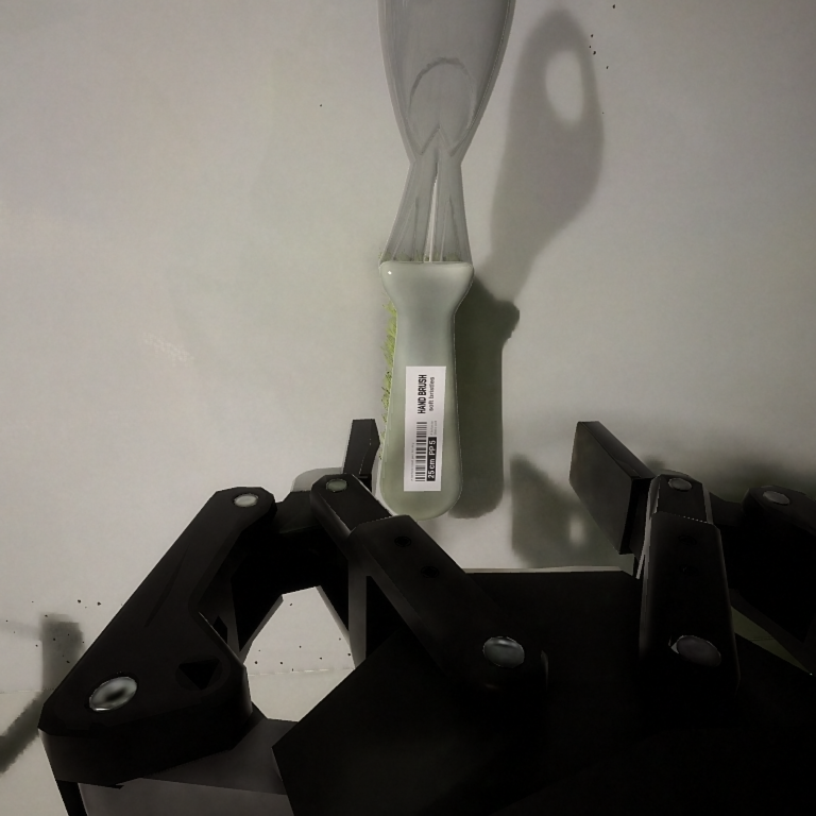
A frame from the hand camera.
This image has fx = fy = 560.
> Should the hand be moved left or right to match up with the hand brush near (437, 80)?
Left.
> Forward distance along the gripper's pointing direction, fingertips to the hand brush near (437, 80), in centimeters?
2.9 centimeters.
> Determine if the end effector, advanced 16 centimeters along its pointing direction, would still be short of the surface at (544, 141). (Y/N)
N.
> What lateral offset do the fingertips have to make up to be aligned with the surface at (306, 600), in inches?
3.0 inches left.
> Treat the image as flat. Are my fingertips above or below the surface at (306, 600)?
Above.
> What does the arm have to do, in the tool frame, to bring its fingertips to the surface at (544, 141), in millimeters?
46 millimeters right, 92 millimeters up, 116 millimeters forward.
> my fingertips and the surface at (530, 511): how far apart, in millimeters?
157 millimeters.
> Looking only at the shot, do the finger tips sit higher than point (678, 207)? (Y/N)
N.
